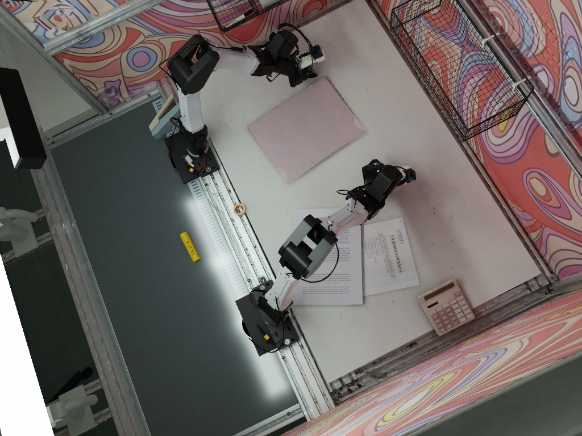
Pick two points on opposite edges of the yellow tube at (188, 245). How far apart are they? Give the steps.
Actual size ≈ 10.4 cm
Edges: (182, 232), (197, 261)
Size in pixels = √((197 - 182)² + (261 - 232)²) = 33 px
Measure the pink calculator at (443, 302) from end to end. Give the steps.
Actual size ≈ 12.8 cm
Edges: (435, 287), (456, 327)
Size in pixels = √((456 - 435)² + (327 - 287)²) = 45 px
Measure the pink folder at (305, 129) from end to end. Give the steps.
Actual size ≈ 30.7 cm
Edges: (267, 156), (344, 103)
Size in pixels = √((344 - 267)² + (156 - 103)²) = 93 px
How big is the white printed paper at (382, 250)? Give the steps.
Actual size ≈ 21.0 cm
Edges: (377, 222), (391, 290)
Size in pixels = √((391 - 377)² + (290 - 222)²) = 69 px
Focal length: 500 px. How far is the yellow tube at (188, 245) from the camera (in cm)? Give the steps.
Distance = focal length × actual size / size in pixels = 500 × 10.4 / 33 = 157.6 cm
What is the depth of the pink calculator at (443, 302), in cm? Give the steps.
Distance = focal length × actual size / size in pixels = 500 × 12.8 / 45 = 142.2 cm
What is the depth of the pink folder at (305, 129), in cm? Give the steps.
Distance = focal length × actual size / size in pixels = 500 × 30.7 / 93 = 165.1 cm
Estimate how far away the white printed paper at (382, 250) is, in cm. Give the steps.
Distance = focal length × actual size / size in pixels = 500 × 21.0 / 69 = 152.2 cm
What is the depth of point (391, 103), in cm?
161.8
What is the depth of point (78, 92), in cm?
158.6
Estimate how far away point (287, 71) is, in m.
1.545
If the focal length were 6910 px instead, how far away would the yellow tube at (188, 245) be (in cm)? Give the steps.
Distance = focal length × actual size / size in pixels = 6910 × 10.4 / 33 = 2177.7 cm
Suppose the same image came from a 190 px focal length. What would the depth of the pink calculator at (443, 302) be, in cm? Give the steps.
Distance = focal length × actual size / size in pixels = 190 × 12.8 / 45 = 54.0 cm
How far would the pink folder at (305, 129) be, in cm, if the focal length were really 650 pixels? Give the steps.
Distance = focal length × actual size / size in pixels = 650 × 30.7 / 93 = 214.6 cm
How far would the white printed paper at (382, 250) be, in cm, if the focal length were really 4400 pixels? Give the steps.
Distance = focal length × actual size / size in pixels = 4400 × 21.0 / 69 = 1339.1 cm
